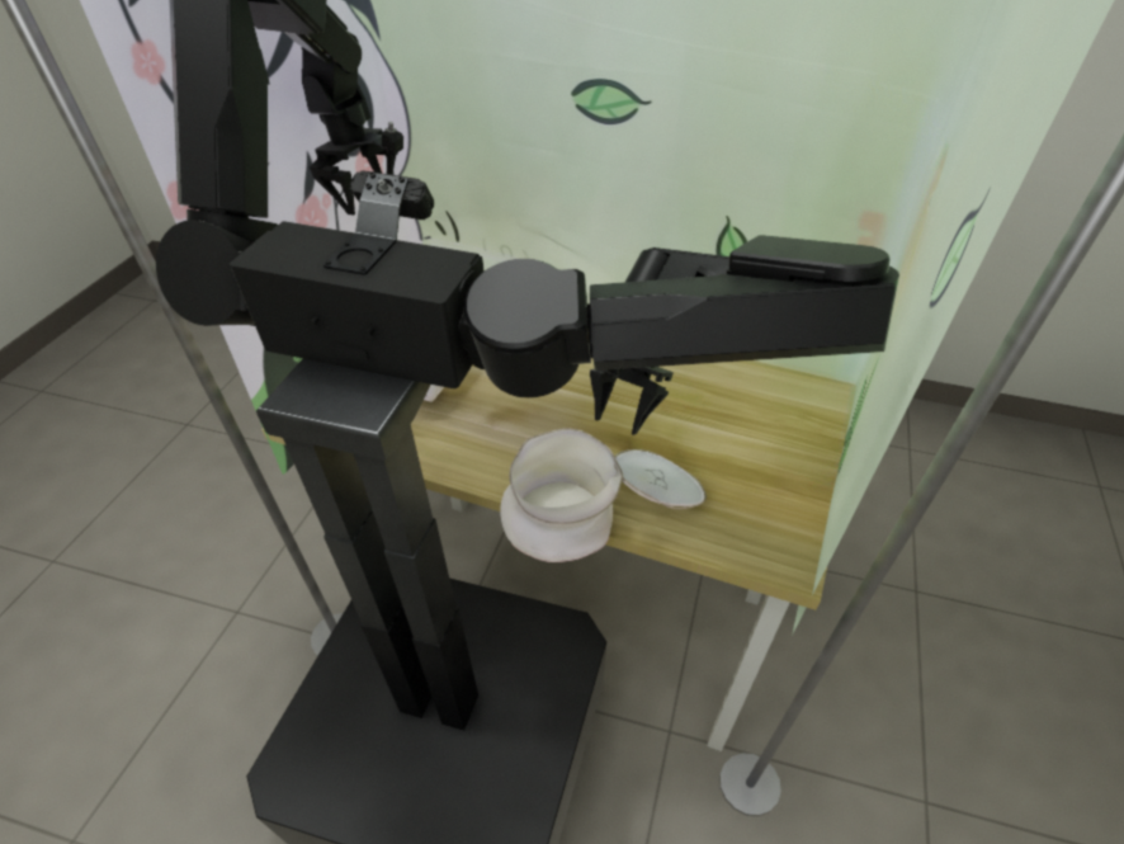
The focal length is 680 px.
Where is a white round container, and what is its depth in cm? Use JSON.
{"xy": [547, 526], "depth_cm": 101.6}
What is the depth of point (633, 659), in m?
1.779
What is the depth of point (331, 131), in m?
1.070
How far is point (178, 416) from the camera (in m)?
2.347
